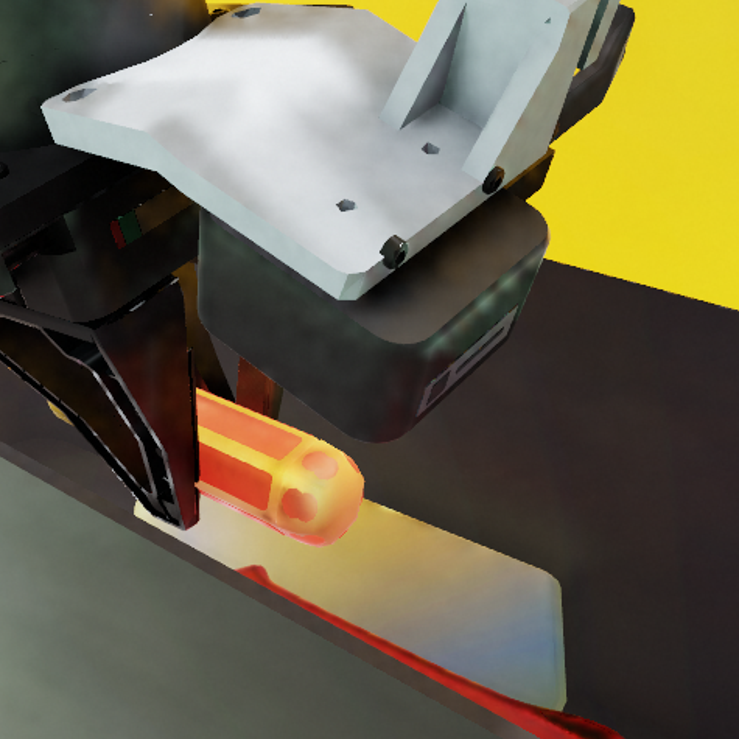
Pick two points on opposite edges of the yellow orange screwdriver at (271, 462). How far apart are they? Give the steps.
Physical size: about 2.2 cm
Edges: (249, 517), (287, 426)
Size in the image = sqrt((287 - 249)^2 + (517 - 426)^2) = 99 px
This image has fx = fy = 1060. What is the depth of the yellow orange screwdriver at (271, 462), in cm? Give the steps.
Depth = focal length * physical size / size in the image = 1060 * 2.2 / 99 = 23.6 cm
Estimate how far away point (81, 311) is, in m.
0.182
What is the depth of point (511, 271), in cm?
15.6
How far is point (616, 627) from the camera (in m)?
0.273
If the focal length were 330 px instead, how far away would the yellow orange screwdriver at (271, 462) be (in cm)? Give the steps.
Depth = focal length * physical size / size in the image = 330 * 2.2 / 99 = 7.3 cm
